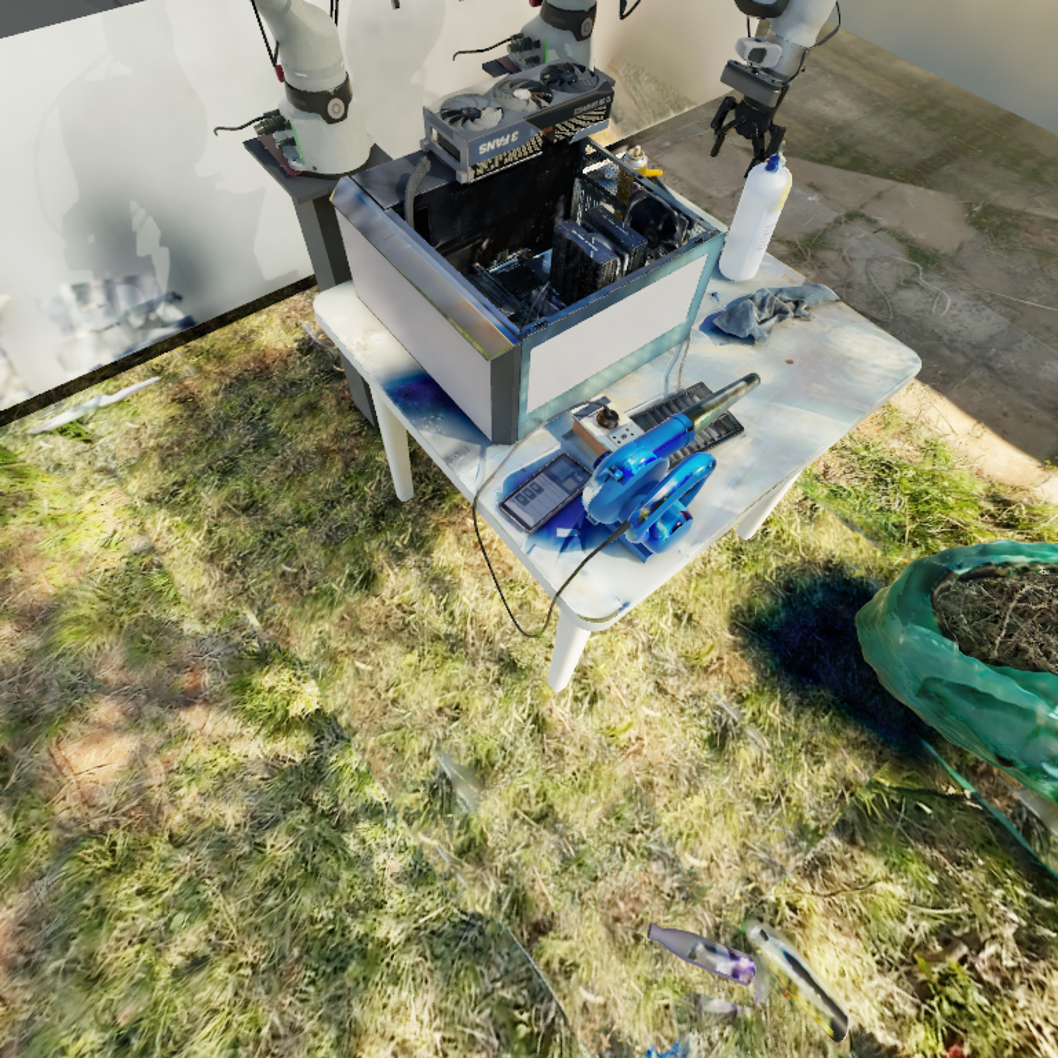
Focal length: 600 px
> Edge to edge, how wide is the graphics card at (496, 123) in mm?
Around 153 mm
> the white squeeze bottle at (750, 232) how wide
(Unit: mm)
Around 80 mm
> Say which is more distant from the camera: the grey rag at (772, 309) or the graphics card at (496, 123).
The grey rag
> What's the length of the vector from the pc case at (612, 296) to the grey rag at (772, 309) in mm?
Around 460 mm
